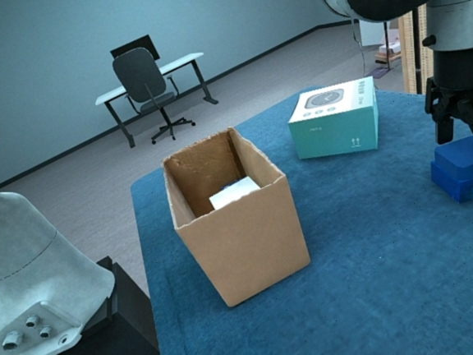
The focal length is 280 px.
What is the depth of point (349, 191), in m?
0.507
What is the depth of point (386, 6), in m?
0.267
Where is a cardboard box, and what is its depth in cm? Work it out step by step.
Location: (255, 225)
Edge pixels: (183, 240), (288, 183)
Apparent span = sqrt((288 - 183)^2 + (240 - 183)^2) = 119 px
True span ≈ 14.1 cm
Depth = focal length * true span / apparent span = 280 * 14.1 / 119 = 33.2 cm
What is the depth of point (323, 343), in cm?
31.8
